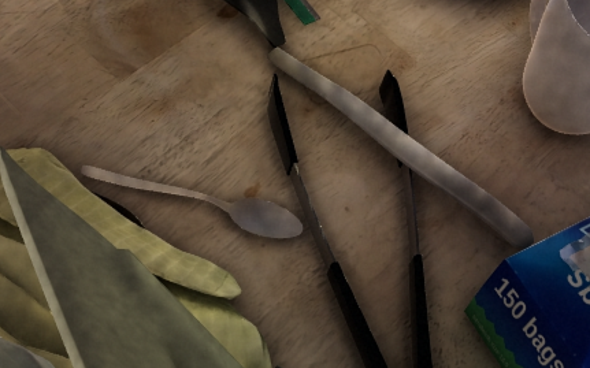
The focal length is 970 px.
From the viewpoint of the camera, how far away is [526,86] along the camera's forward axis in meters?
0.71

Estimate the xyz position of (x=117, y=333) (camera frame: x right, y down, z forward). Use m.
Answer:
(-0.055, 0.046, 0.307)

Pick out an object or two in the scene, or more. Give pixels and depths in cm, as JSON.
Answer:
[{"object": "black slotted turner", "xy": [258, 4], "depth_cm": 71.3}, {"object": "spoon", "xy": [274, 216], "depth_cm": 64.0}]

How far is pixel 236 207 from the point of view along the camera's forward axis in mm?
634

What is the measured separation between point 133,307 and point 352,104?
0.37m

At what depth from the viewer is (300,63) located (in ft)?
2.29

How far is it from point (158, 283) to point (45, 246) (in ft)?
0.14

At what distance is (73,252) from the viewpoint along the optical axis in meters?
0.33

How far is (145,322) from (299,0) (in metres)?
0.47

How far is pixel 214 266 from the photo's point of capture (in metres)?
0.59

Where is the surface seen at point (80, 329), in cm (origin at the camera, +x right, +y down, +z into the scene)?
(-6.5, 4.4, 29.6)

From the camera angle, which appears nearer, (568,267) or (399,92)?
(568,267)

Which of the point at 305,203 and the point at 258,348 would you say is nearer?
the point at 258,348

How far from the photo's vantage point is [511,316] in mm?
583

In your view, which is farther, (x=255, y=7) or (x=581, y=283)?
(x=255, y=7)

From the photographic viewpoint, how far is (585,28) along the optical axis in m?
0.72

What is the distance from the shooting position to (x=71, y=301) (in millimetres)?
304
